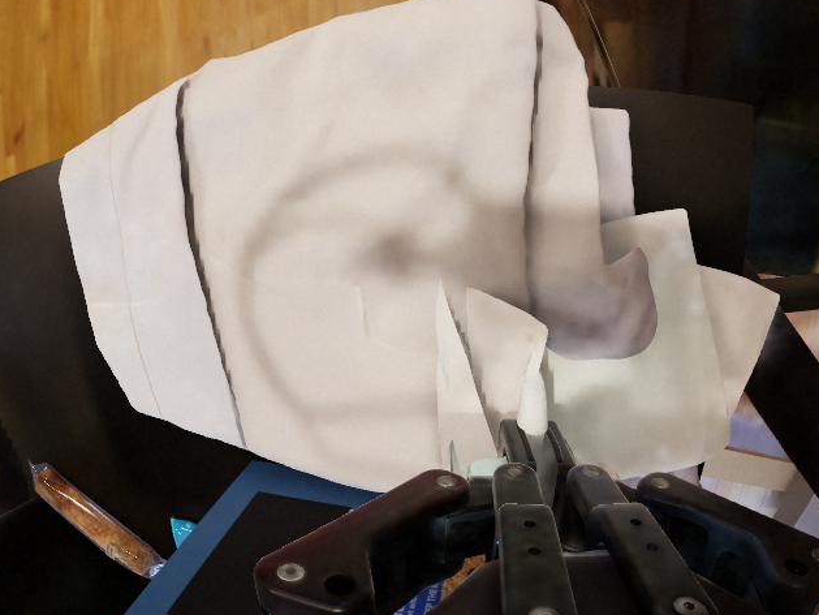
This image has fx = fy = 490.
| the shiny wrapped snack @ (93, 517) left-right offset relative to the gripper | 31.4 centimeters left |
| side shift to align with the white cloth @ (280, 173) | 9.5 centimeters left |
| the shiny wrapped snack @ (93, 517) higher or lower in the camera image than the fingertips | lower |
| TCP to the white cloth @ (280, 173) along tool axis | 4.0 centimeters |
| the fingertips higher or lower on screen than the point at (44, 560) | higher |
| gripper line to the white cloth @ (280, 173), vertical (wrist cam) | 9.7 centimeters up |
